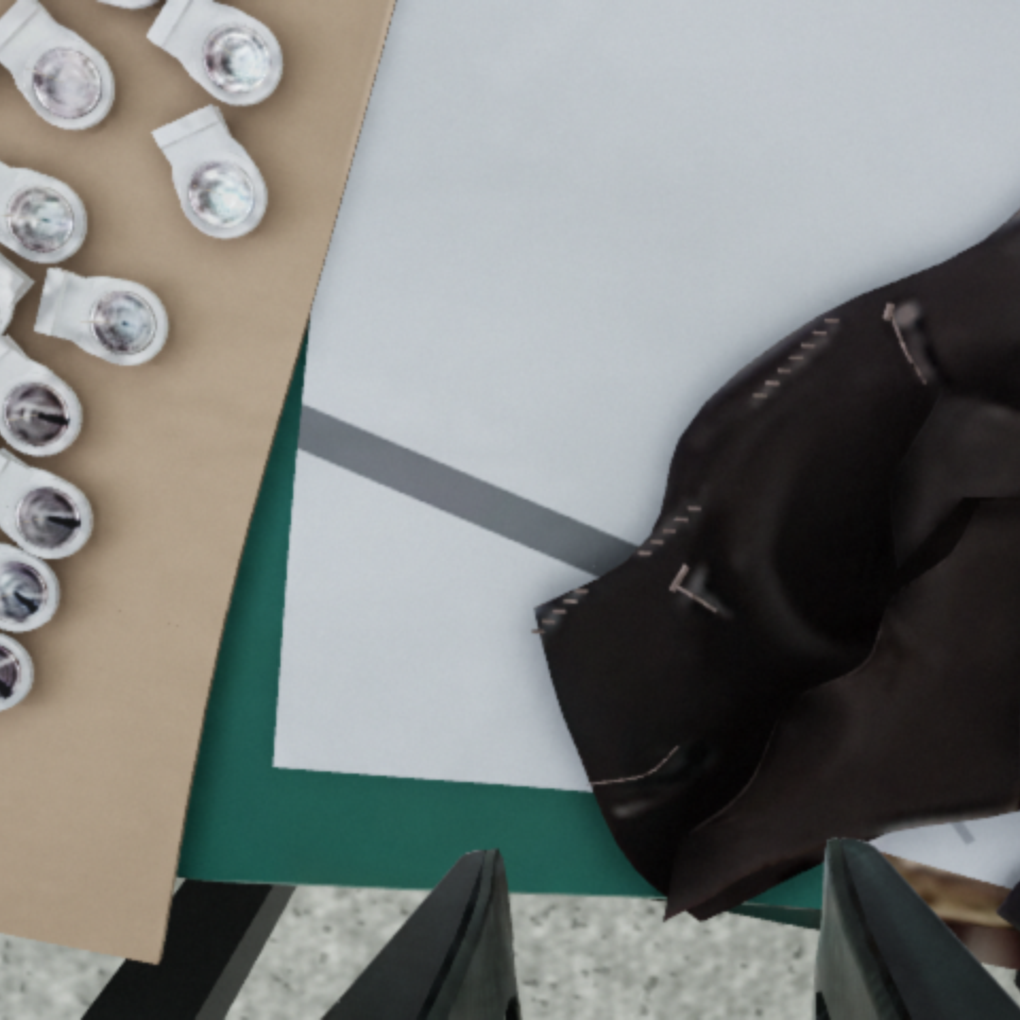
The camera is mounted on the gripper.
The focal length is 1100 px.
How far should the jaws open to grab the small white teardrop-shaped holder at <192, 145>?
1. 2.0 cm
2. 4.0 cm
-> 1
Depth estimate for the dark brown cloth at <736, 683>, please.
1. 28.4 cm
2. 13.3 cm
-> 1
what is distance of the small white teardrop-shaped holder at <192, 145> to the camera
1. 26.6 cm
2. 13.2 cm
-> 1
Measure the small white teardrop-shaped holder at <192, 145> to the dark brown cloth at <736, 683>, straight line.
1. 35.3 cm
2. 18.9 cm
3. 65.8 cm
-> 2
